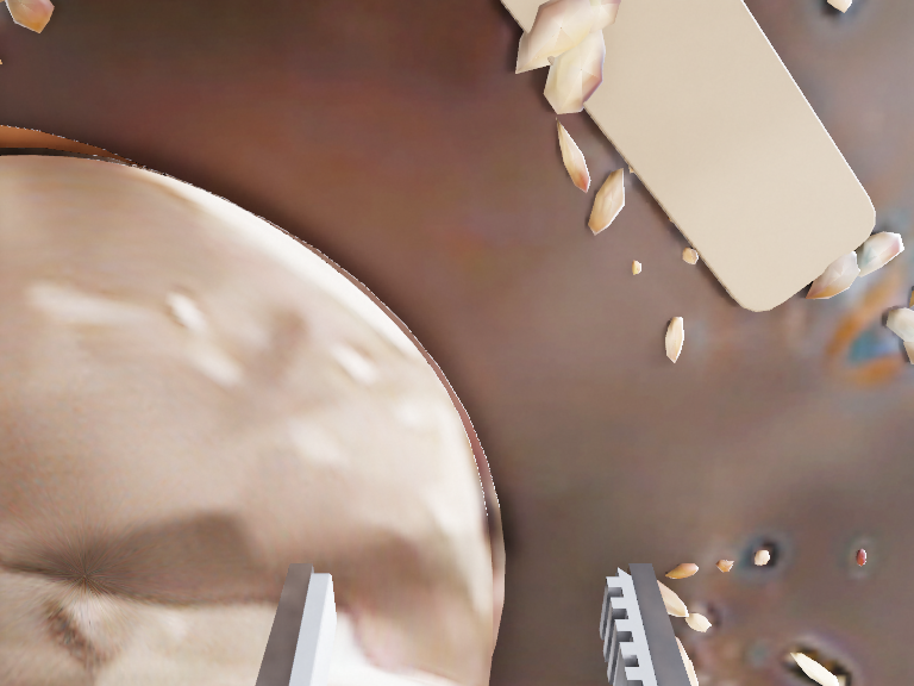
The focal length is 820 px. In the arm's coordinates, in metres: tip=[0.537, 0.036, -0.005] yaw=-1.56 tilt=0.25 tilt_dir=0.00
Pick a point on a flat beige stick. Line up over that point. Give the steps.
Flat beige stick: at (699, 141)
Where the gripper would land: (468, 548)
Offset right in the picture: about 0.036 m
Offset up in the picture: about 0.069 m
Picture right, in the arm's axes = (cos(yaw), sin(yaw)) = (cos(-1.56), sin(-1.56)) = (0.011, -1.000)
Picture up, in the arm's axes = (-sin(yaw), cos(yaw)) = (1.000, 0.011)
Move = offset right * picture right + offset up * picture up = 0.036 * (0.011, -1.000) + 0.069 * (1.000, 0.011) = (0.069, -0.035) m
Target = tip + move = (0.537, 0.036) + (0.069, -0.035) = (0.606, 0.001) m
Distance to move = sqrt(0.069^2 + (-0.035)^2) = 0.077 m
Lined up before moving (within 0.02 m)? 0.077 >= 0.02, so no
